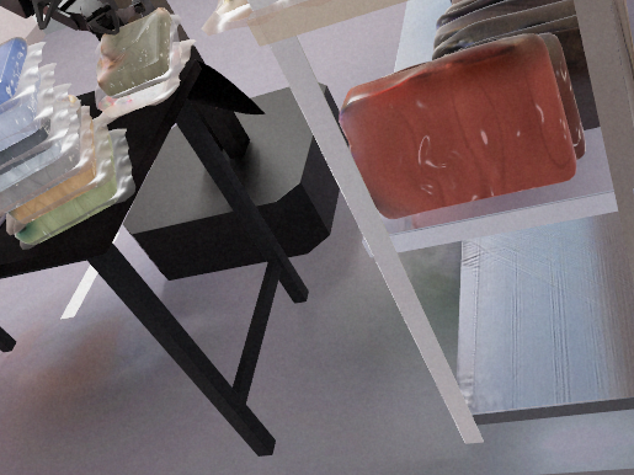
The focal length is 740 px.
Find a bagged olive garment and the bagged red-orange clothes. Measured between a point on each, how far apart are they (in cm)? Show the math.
Bagged olive garment: pixel (155, 51), depth: about 156.1 cm
Bagged red-orange clothes: pixel (411, 131), depth: about 103.8 cm
Gap across the image: about 54.4 cm
Depth gap = 156.1 - 103.8 = 52.3 cm
Distance = sqrt(gap across the image^2 + depth gap^2) = sqrt(54.4^2 + 52.3^2) = 75.5 cm
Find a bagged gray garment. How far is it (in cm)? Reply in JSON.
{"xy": [1, 199], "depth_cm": 123.2}
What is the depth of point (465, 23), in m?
1.215
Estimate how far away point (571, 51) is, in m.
1.061
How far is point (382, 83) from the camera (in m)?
1.025
